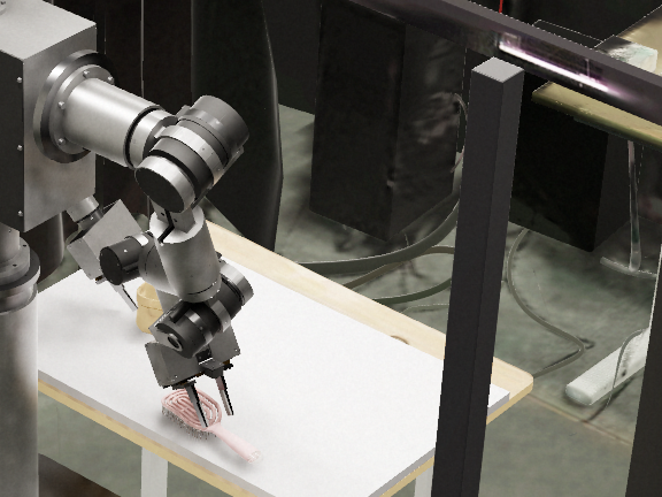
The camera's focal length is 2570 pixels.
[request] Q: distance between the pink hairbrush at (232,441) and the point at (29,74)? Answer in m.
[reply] 0.75 m.
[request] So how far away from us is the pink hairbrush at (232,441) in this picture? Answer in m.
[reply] 4.18 m.
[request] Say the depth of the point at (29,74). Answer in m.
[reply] 3.79 m.
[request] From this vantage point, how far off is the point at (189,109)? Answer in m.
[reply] 3.75 m.
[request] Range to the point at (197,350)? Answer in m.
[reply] 3.92 m.
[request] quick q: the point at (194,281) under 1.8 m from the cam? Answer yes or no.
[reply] No.
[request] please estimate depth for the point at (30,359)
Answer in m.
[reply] 4.19 m.
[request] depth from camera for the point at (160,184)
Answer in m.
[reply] 3.70 m.
